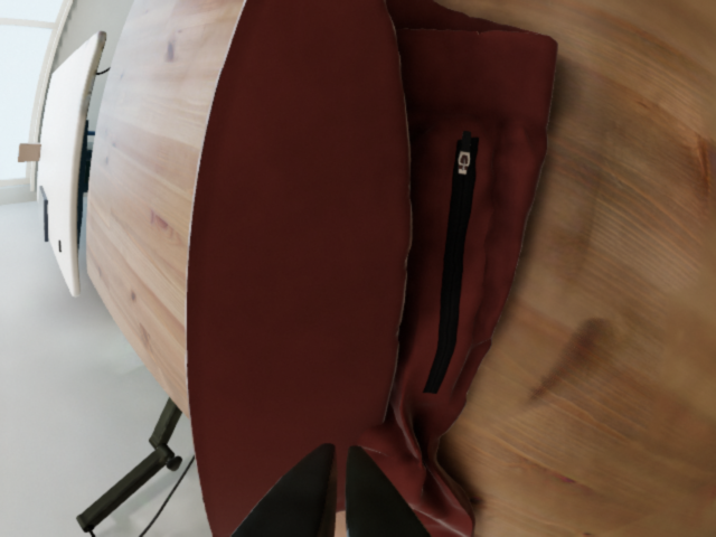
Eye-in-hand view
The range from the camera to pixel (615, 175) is one hundred twenty-one millimetres.
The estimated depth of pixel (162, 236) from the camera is three hundred eighteen millimetres.
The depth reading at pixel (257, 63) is eighty-six millimetres.
